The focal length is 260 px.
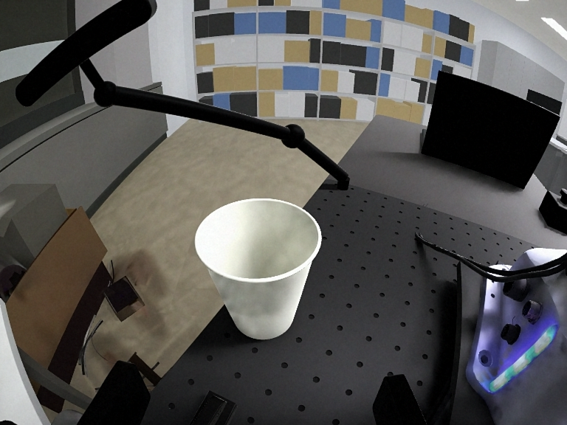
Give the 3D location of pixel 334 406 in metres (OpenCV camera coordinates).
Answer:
(0.041, 0.156, 0.163)

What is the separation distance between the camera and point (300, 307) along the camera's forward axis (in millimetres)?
246

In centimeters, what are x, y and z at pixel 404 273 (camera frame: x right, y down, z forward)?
(14.5, 7.3, 27.9)

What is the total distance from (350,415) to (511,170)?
70.6 cm

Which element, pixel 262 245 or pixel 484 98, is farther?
pixel 484 98

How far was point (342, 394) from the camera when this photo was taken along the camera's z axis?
0.561 feet

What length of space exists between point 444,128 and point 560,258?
53.7 centimetres

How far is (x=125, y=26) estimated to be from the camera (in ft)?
0.460

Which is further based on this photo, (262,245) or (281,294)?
(262,245)

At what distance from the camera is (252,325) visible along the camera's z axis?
0.634ft

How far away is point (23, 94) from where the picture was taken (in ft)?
0.454

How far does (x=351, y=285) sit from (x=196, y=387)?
189mm

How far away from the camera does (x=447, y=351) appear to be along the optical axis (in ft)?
0.626

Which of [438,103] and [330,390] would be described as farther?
[438,103]

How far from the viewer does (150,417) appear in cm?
14.3

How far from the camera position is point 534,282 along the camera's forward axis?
132 mm

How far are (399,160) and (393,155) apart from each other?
0.031 m
